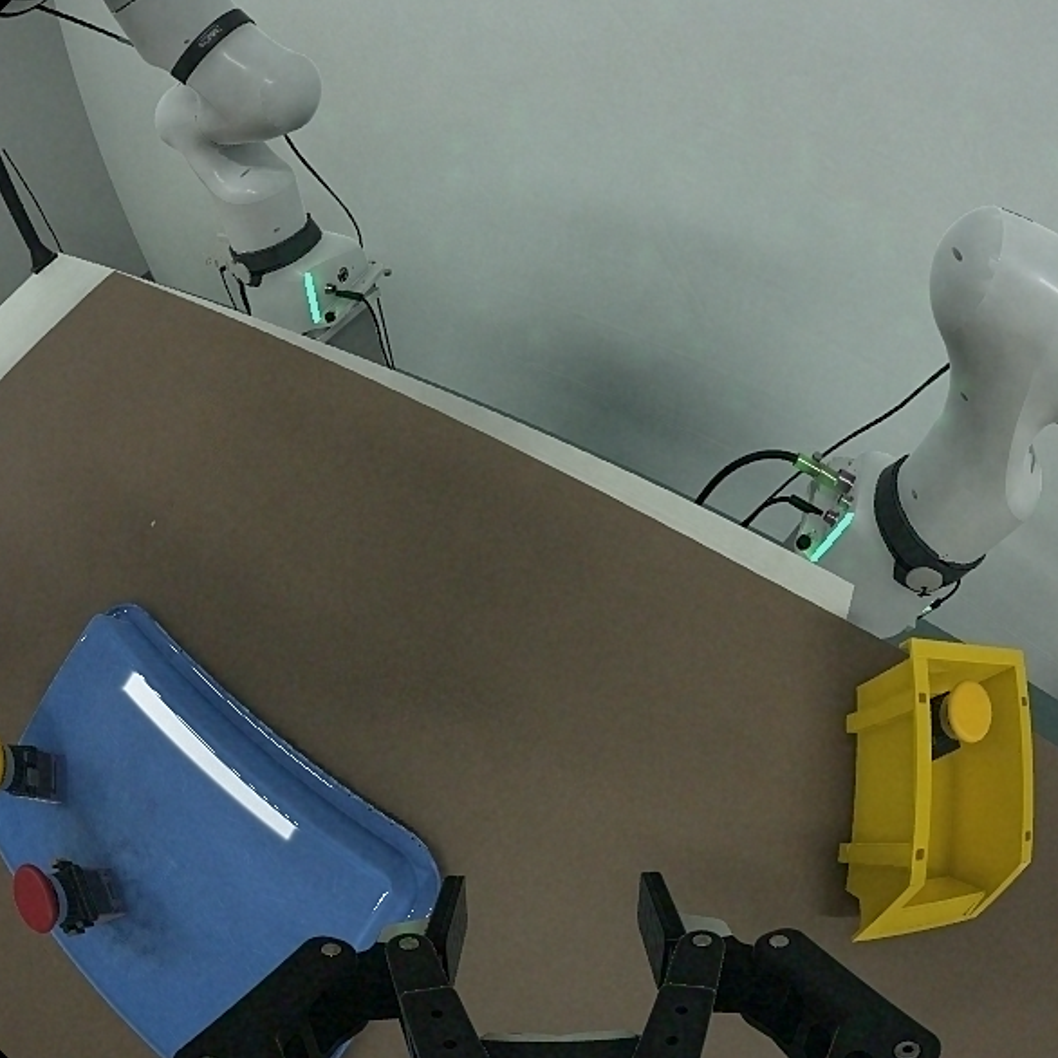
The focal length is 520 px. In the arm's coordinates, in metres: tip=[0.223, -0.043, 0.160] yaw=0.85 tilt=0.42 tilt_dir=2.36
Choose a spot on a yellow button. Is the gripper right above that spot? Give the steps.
Yellow button: at (35, 777)
Spot straight below the gripper: (540, 856)
Offset right in the image ≈ -0.312 m
Offset up in the image ≈ -0.008 m, after correcting for the viewing angle (in raw pixels, the point is above the landing spot)
Image right, in the arm's axes = (cos(yaw), sin(yaw)) = (cos(0.85), sin(0.85)) = (0.660, 0.751)
Image up, in the arm's axes = (-sin(yaw), cos(yaw)) = (-0.751, 0.660)
Move = offset right × image right + offset up × image up = -0.312 × (0.660, 0.751) + (-0.008) × (-0.751, 0.660) = (-0.200, -0.240) m
New position = tip + move = (0.223, -0.043) + (-0.200, -0.240) = (0.023, -0.283) m
Distance to move = √((-0.200)² + (-0.240)²) = 0.312 m
Lined up (within 0.02 m)? 0.312 ≥ 0.02, so no
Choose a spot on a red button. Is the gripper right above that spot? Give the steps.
Red button: at (96, 903)
Spot straight below the gripper: (540, 856)
Offset right in the image ≈ -0.252 m
Offset up in the image ≈ -0.071 m
Image right, in the arm's axes = (cos(yaw), sin(yaw)) = (cos(0.85), sin(0.85)) = (0.660, 0.751)
Image up, in the arm's axes = (-sin(yaw), cos(yaw)) = (-0.751, 0.660)
Move = offset right × image right + offset up × image up = -0.252 × (0.660, 0.751) + (-0.071) × (-0.751, 0.660) = (-0.113, -0.236) m
New position = tip + move = (0.223, -0.043) + (-0.113, -0.236) = (0.110, -0.279) m
Distance to move = √((-0.113)² + (-0.236)²) = 0.262 m
Lined up (within 0.02 m)? 0.262 ≥ 0.02, so no
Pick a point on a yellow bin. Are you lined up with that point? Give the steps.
Yellow bin: at (965, 827)
Spot straight below the gripper: (540, 856)
Offset right in the image ≈ 0.288 m
Offset up in the image ≈ -0.029 m, after correcting for the viewing angle (in raw pixels, the point is above the landing spot)
Image right, in the arm's axes = (cos(yaw), sin(yaw)) = (cos(0.85), sin(0.85)) = (0.660, 0.751)
Image up, in the arm's axes = (-sin(yaw), cos(yaw)) = (-0.751, 0.660)
Move = offset right × image right + offset up × image up = 0.288 × (0.660, 0.751) + (-0.029) × (-0.751, 0.660) = (0.212, 0.197) m
New position = tip + move = (0.223, -0.043) + (0.212, 0.197) = (0.435, 0.154) m
Distance to move = √(0.212² + 0.197²) = 0.289 m
Lined up (within 0.02 m)? 0.289 ≥ 0.02, so no
